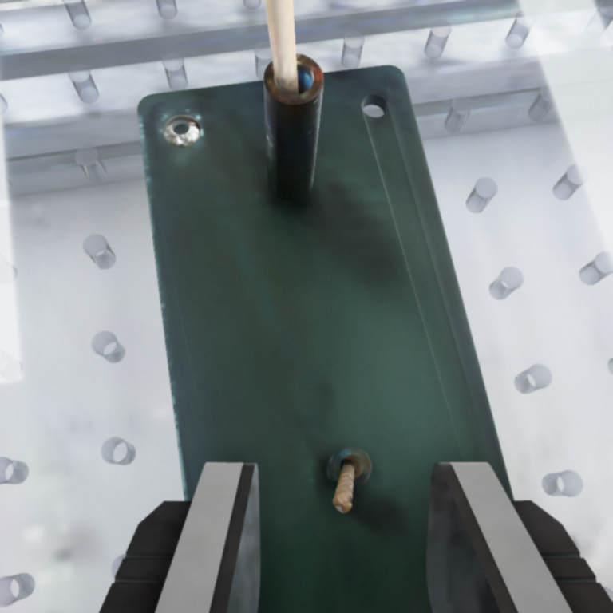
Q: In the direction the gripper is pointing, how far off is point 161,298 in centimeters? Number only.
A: 7.3
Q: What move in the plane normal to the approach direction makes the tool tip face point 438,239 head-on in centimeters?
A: 2.7 to the right / 2.5 up
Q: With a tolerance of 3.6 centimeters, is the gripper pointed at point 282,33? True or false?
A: false
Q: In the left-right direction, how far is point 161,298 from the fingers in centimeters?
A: 3.9 to the left
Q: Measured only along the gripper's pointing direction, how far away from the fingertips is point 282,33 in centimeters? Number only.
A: 4.7
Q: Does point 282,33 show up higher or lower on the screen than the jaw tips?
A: higher
